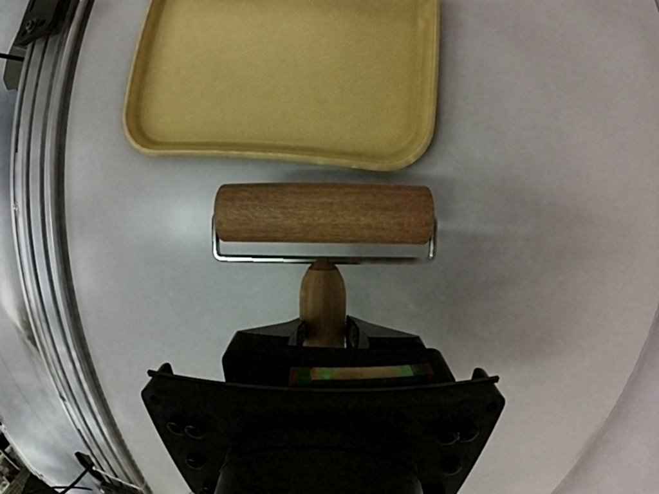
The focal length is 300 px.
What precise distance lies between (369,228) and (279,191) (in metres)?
0.04

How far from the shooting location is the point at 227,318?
21.4cm

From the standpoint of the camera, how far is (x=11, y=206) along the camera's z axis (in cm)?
18.1

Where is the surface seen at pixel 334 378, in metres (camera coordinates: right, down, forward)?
(0.001, 0.034, 0.071)

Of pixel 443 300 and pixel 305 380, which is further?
pixel 443 300

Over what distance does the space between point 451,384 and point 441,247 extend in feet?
0.48

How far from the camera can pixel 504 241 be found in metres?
0.20

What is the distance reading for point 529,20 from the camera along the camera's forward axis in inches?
6.18

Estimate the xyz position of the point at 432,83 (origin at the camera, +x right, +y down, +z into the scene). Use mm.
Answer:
(66, -106, 163)

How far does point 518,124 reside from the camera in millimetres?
179

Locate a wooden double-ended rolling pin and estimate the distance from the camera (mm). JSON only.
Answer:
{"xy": [259, 206], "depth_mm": 130}

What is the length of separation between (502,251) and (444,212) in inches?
2.37

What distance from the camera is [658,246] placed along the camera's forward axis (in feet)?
0.65

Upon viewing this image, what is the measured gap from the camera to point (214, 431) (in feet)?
0.23

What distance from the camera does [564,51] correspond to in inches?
6.35

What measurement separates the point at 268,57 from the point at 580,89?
10.44 inches

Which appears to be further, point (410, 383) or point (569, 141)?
point (569, 141)

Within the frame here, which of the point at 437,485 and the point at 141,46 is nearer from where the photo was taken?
the point at 437,485
